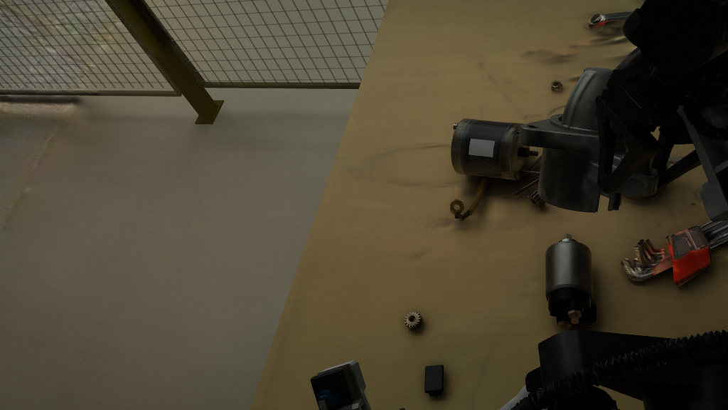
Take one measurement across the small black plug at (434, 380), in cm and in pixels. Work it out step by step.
Real size ≈ 3.3 cm
Edges: (434, 365), (434, 396)
Size in the image = 396 − 365 = 31 px
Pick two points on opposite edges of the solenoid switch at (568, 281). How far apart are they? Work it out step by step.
Real size ≈ 4.9 cm
Edges: (545, 284), (592, 280)
Size in the image = √((592 − 545)² + (284 − 280)²) = 47 px
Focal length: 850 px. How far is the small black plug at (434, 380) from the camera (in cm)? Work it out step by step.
Distance from the camera = focal length × real size ÷ size in the image = 850 × 3.3 ÷ 31 = 90.5 cm
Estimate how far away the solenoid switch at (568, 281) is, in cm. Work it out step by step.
Distance from the camera = focal length × real size ÷ size in the image = 850 × 4.9 ÷ 47 = 88.6 cm
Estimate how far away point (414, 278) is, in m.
1.026
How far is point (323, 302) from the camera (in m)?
1.055
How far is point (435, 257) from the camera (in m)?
1.033
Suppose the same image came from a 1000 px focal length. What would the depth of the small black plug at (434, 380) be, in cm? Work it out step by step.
Distance from the camera = focal length × real size ÷ size in the image = 1000 × 3.3 ÷ 31 = 106.5 cm
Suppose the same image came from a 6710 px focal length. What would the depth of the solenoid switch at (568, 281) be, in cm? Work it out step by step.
Distance from the camera = focal length × real size ÷ size in the image = 6710 × 4.9 ÷ 47 = 699.6 cm
